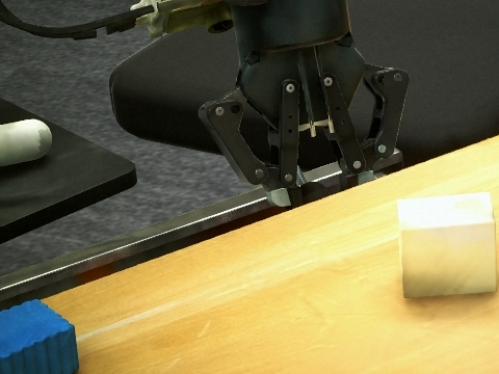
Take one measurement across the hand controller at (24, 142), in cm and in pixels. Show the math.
Physical size ≈ 3.1 cm
Edge pixels: (20, 121), (28, 160)
Apparent size = √((28 − 20)² + (160 − 121)²) = 40 px
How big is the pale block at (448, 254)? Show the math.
Physical size ≈ 5.7 cm
Edge pixels: (444, 196), (451, 294)
Apparent size = √((451 − 444)² + (294 − 196)²) = 98 px
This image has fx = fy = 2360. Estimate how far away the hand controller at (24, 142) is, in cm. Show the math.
Depth = focal length × physical size / apparent size = 2360 × 3.1 / 40 = 182.9 cm
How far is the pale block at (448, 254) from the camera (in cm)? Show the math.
Depth = focal length × physical size / apparent size = 2360 × 5.7 / 98 = 137.3 cm
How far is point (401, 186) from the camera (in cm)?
146.1
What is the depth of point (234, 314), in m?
1.333
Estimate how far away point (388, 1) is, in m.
2.675
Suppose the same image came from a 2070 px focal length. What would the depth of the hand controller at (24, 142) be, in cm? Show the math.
Depth = focal length × physical size / apparent size = 2070 × 3.1 / 40 = 160.4 cm
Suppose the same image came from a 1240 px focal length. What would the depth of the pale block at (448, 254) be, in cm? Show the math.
Depth = focal length × physical size / apparent size = 1240 × 5.7 / 98 = 72.1 cm
